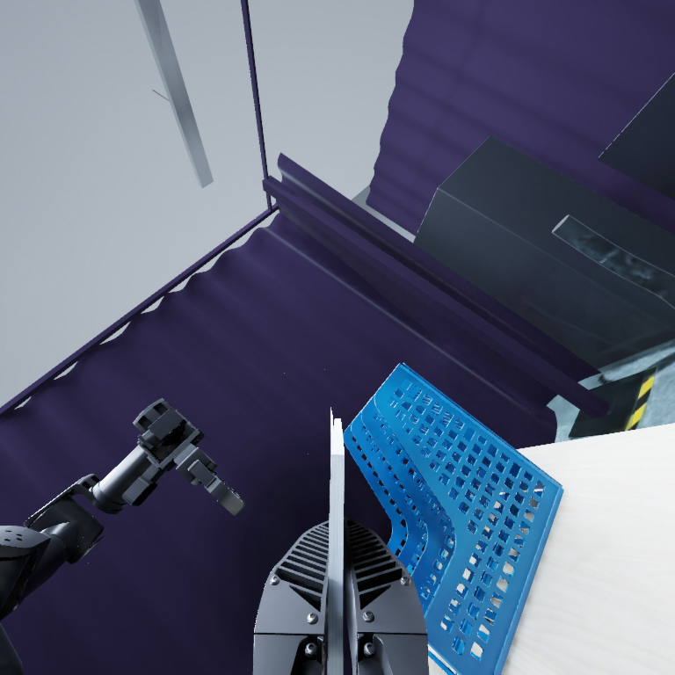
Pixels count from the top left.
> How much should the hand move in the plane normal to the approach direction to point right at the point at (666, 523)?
300 mm to the right / 68 mm down.
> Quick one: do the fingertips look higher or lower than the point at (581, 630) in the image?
Higher.
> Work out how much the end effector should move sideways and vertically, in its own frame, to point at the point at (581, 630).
223 mm to the right / 168 mm down.
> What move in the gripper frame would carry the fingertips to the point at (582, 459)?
338 mm to the right / 71 mm down / 276 mm forward.
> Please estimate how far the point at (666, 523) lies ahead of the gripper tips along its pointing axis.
Roughly 127 mm.
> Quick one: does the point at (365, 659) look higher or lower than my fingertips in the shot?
Lower.
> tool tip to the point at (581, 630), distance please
Roughly 307 mm.
